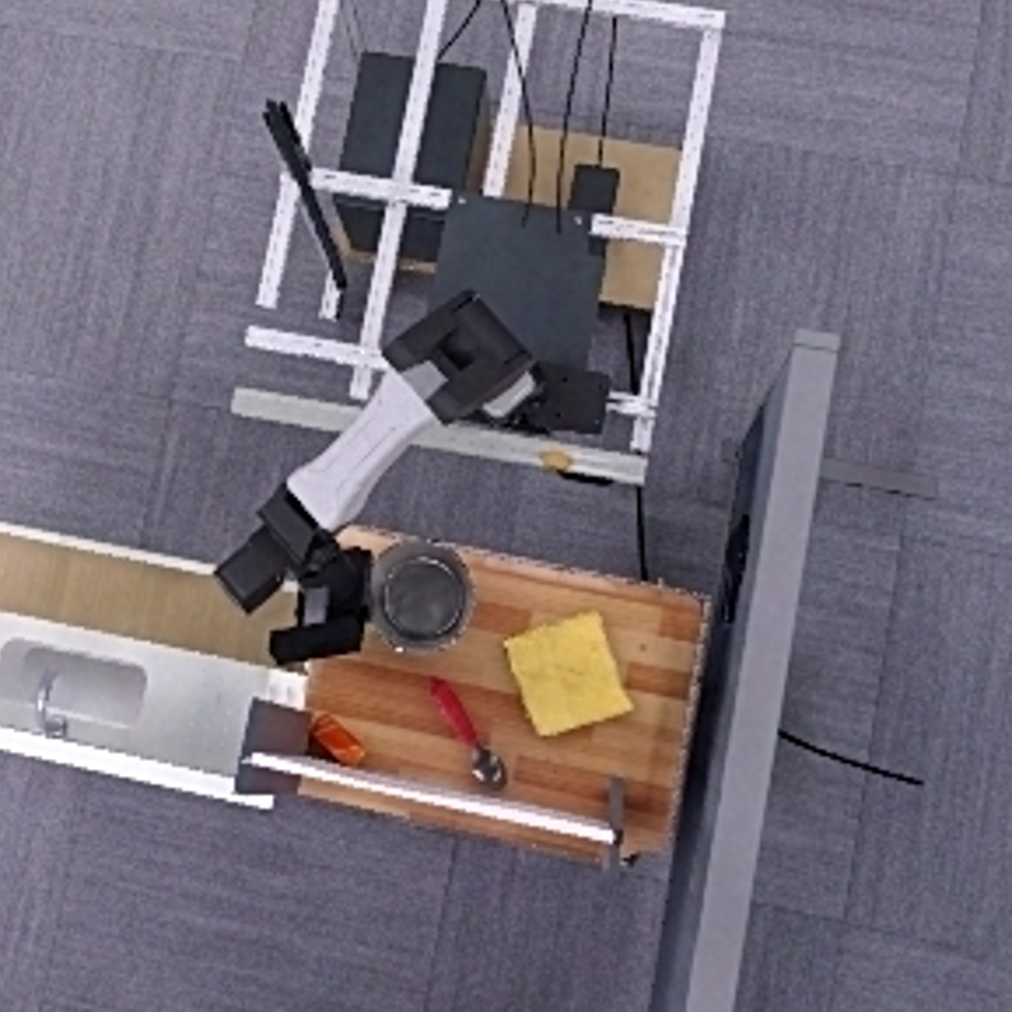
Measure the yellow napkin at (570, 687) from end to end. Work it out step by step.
True size ≈ 10.7 cm
Edges: (549, 626), (584, 724)
Size in the image = √((584 − 549)² + (724 − 626)²) = 104 px
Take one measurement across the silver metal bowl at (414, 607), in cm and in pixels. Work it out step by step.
True size ≈ 12.2 cm
Edges: (423, 539), (423, 654)
Size in the image = 654 − 539 = 115 px
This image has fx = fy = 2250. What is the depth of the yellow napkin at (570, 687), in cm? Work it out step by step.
Distance from the camera = focal length × true size / size in the image = 2250 × 10.7 / 104 = 231.5 cm
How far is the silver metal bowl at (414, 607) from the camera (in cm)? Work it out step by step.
Distance from the camera = focal length × true size / size in the image = 2250 × 12.2 / 115 = 238.7 cm
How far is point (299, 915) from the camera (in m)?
2.974
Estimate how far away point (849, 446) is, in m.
2.995
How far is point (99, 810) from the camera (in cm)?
304.6
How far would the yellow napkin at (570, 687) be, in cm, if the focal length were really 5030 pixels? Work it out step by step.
Distance from the camera = focal length × true size / size in the image = 5030 × 10.7 / 104 = 517.5 cm
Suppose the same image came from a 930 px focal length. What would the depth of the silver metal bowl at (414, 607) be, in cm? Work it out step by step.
Distance from the camera = focal length × true size / size in the image = 930 × 12.2 / 115 = 98.7 cm
